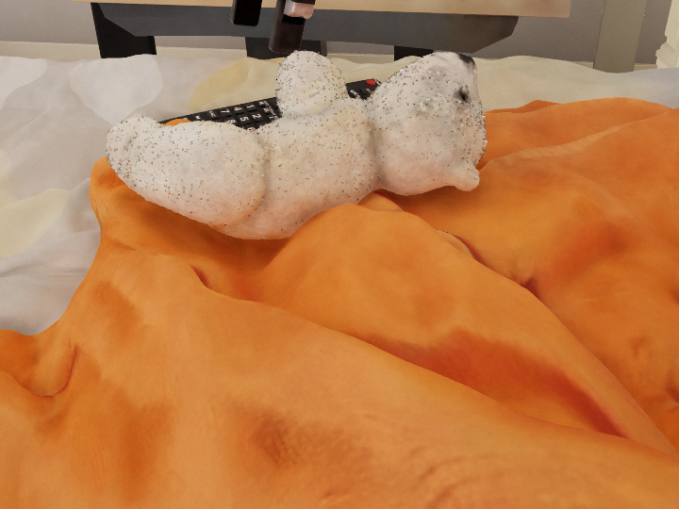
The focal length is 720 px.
the spot at pixel 179,260 z distance from camera ... 26.8 cm
further back: the spot at pixel 534,300 or the spot at pixel 77,297 ... the spot at pixel 77,297
camera range to the white stuffed toy at pixel 239,194 ... 32.4 cm
the spot at pixel 57,200 rearward offset from the spot at pixel 111,458 ... 21.3 cm
lens-to-spot at pixel 659,203 distance ... 37.1 cm
the spot at pixel 464,287 distance from lens ... 27.0 cm
